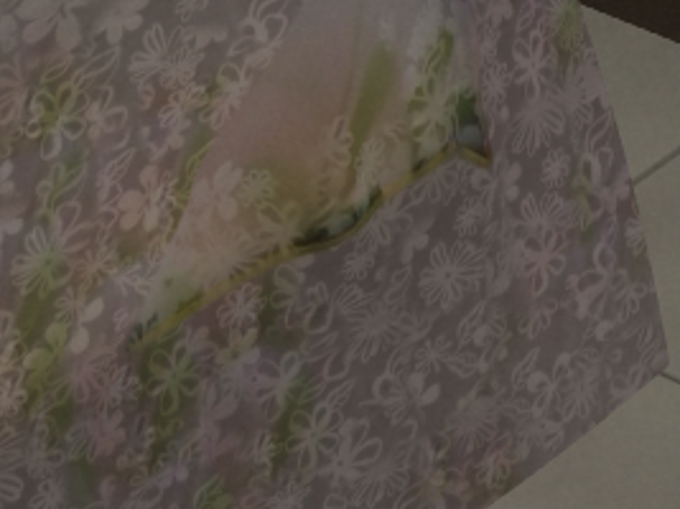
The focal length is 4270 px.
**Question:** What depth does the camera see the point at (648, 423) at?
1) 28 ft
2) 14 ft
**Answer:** 2)

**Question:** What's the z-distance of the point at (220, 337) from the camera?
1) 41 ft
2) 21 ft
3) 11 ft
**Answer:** 3)

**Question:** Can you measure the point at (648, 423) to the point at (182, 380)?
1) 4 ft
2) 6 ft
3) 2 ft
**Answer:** 1)

